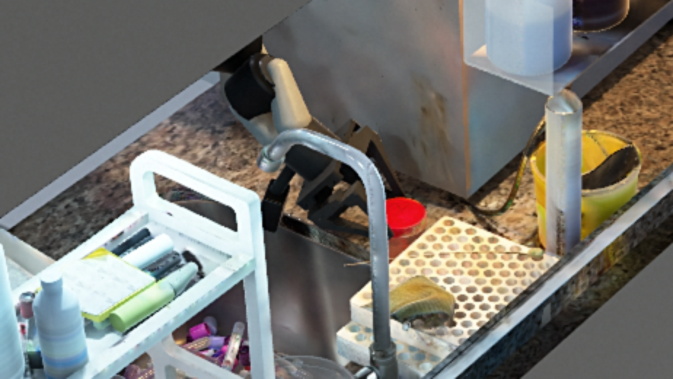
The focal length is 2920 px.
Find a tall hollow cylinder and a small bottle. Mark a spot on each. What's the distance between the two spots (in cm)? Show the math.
Tall hollow cylinder: pixel (561, 200), depth ≈ 302.6 cm
Small bottle: pixel (61, 308), depth ≈ 243.0 cm
Difference in the image plane ≈ 44.2 cm
Depth difference = 302.6 - 243.0 = 59.6 cm
Straight-line distance = √(difference in the image plane² + depth difference²) = √(44.2² + 59.6²) = 74.2 cm
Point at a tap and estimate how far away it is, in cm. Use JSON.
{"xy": [386, 360], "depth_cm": 291.9}
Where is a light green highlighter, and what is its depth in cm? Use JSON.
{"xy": [174, 279], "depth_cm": 255.9}
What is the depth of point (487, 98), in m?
3.15
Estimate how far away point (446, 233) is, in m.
3.09
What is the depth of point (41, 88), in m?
2.17
